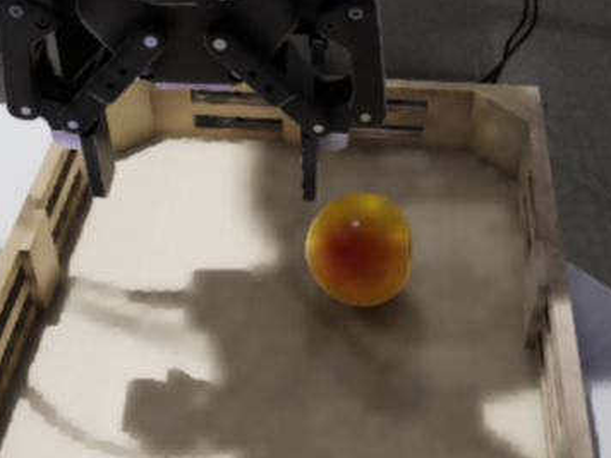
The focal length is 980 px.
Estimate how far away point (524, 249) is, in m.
0.553
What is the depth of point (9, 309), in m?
0.490
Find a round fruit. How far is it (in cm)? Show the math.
Position in the image: (366, 265)
Opposite edges: (358, 193), (358, 305)
Span in the image = 305 - 193 = 112 px
Real span ~ 5.7 cm
Depth = focal length * real span / span in the image = 980 * 5.7 / 112 = 49.9 cm
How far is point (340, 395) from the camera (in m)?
0.480
